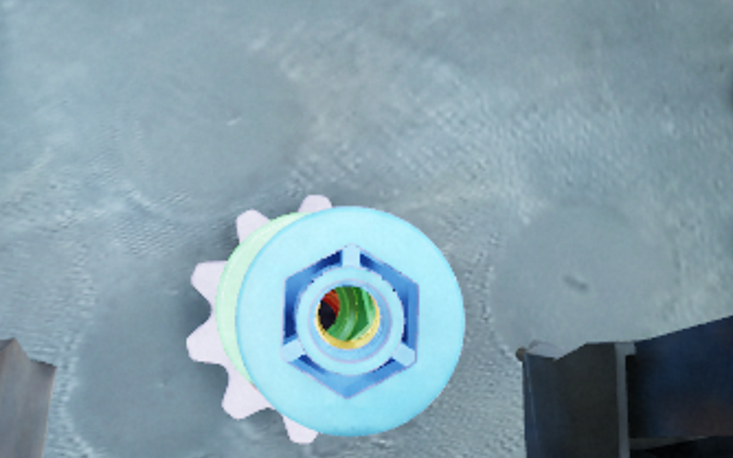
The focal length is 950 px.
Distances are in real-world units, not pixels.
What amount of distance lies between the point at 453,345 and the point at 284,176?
0.278 feet

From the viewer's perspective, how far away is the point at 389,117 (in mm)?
219

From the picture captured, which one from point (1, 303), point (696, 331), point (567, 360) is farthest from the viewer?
point (1, 303)

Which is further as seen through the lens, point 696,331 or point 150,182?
point 150,182

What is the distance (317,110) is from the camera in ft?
0.714

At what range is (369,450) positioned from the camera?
0.218 meters

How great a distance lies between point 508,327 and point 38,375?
0.428 ft

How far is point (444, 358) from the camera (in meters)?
0.144

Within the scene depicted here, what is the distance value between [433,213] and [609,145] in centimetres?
4.3

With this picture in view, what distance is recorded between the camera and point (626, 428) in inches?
3.90

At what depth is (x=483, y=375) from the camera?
220mm

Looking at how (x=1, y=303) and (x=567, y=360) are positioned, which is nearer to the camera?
(x=567, y=360)

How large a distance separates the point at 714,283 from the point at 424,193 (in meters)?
0.069

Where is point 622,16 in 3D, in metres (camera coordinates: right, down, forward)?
(0.059, -0.049, 0.223)

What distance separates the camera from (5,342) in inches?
4.02

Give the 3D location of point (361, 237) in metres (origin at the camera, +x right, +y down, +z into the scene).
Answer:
(-0.001, 0.001, 0.143)

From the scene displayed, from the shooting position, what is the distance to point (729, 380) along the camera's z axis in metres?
0.081
